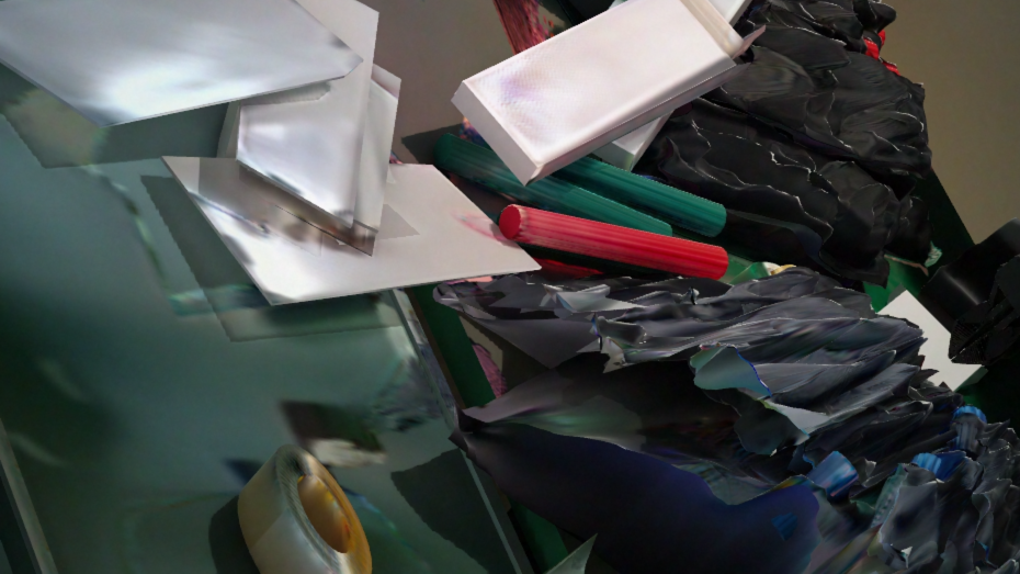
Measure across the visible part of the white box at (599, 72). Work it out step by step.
True span ≈ 13.4 cm
Edges: (575, 25), (630, 131)
Span in pixels = √((630 − 575)² + (131 − 25)²) = 119 px
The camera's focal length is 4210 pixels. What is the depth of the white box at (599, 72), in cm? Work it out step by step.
Distance = focal length × true span ÷ span in pixels = 4210 × 13.4 ÷ 119 = 474.1 cm
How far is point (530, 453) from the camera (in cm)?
409.0
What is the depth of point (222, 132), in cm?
430.5
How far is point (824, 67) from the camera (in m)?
4.837
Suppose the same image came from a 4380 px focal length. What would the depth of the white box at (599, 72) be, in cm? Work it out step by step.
Distance = focal length × true span ÷ span in pixels = 4380 × 13.4 ÷ 119 = 493.2 cm
